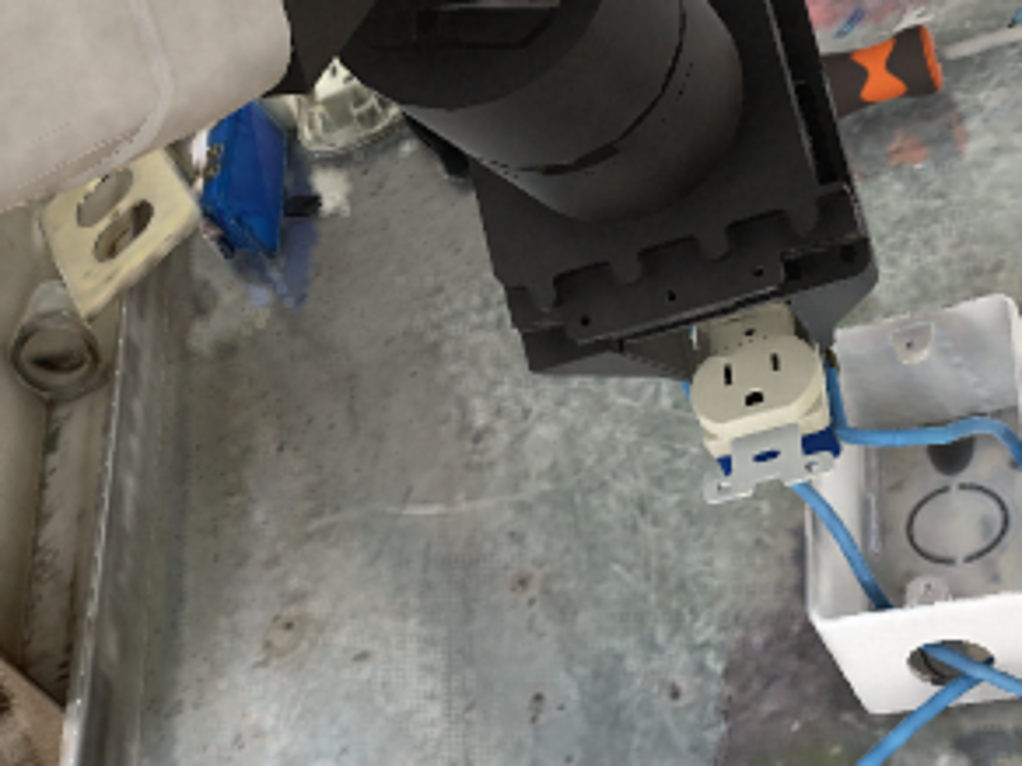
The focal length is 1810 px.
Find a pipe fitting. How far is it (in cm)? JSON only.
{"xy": [64, 358], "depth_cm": 81.8}
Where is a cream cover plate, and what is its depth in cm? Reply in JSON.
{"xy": [78, 264], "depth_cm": 81.3}
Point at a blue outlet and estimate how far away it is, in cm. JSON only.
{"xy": [239, 197], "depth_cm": 77.5}
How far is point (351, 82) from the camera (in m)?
0.807
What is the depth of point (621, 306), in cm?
40.7
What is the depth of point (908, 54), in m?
0.630
